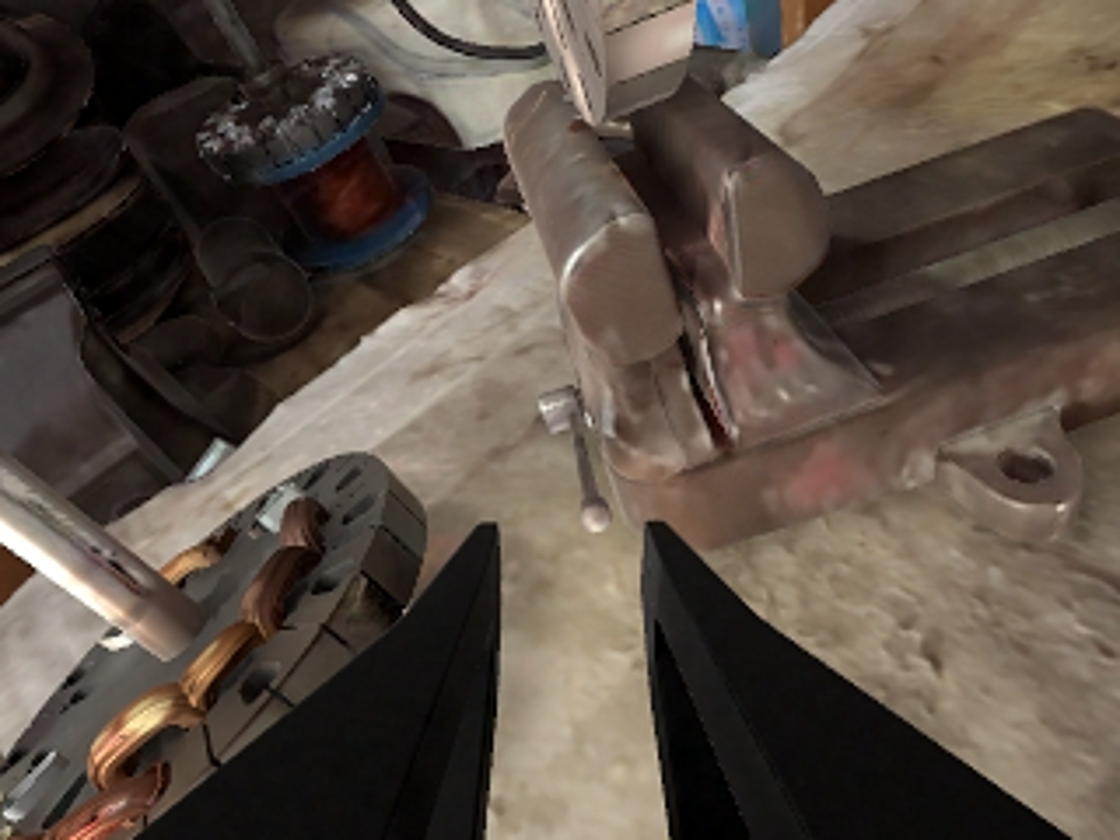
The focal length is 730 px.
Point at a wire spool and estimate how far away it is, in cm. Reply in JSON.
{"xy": [344, 190], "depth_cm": 61.1}
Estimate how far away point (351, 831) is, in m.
0.048
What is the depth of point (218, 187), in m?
0.660
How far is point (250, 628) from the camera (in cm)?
17.9
